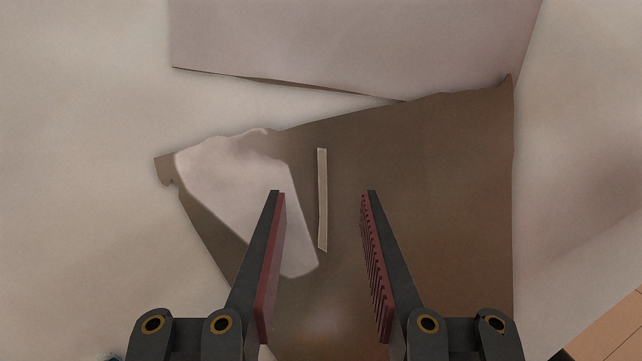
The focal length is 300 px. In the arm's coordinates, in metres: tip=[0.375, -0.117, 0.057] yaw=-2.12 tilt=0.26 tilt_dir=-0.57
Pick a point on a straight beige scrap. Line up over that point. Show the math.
Straight beige scrap: at (324, 242)
Going straight down, the gripper lands at: (322, 186)
Offset right in the picture ≈ 0.002 m
Offset up in the picture ≈ -0.041 m
Picture right, in the arm's axes = (cos(yaw), sin(yaw)) = (cos(-2.12), sin(-2.12)) = (-0.522, -0.853)
Picture up, in the arm's axes = (-sin(yaw), cos(yaw)) = (0.853, -0.522)
Move = offset right × picture right + offset up × picture up = 0.002 × (-0.522, -0.853) + (-0.041) × (0.853, -0.522) = (-0.036, 0.020) m
Goal = tip + move = (0.375, -0.117) + (-0.036, 0.020) = (0.339, -0.097) m
Length of the move = √((-0.036)² + 0.020²) = 0.041 m
Lined up before moving (within 0.02 m)? 0.041 ≥ 0.02, so no
